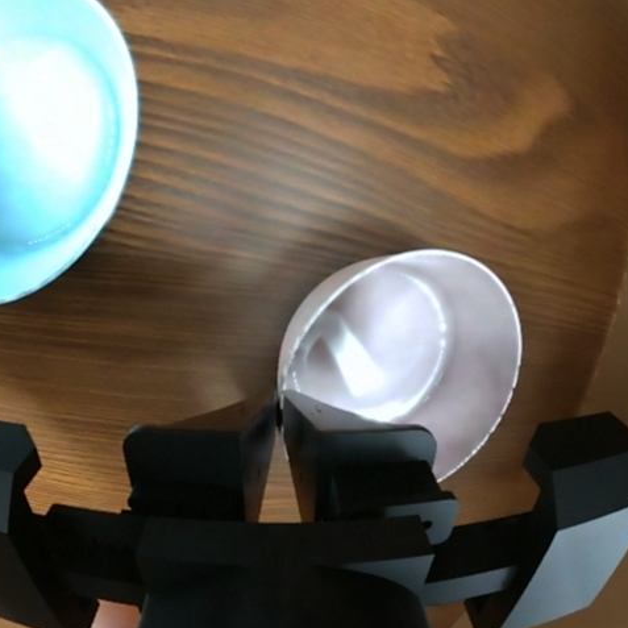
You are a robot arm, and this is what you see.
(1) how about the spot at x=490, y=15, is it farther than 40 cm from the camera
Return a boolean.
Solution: False
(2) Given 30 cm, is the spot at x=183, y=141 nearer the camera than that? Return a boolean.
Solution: True
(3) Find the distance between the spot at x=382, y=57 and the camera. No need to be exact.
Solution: The depth is 17 cm.
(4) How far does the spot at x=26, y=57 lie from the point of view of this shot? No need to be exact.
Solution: Its depth is about 12 cm.
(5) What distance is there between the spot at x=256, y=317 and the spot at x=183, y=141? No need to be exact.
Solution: About 9 cm apart.
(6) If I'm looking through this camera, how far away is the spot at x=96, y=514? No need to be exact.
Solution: 7 cm, roughly.
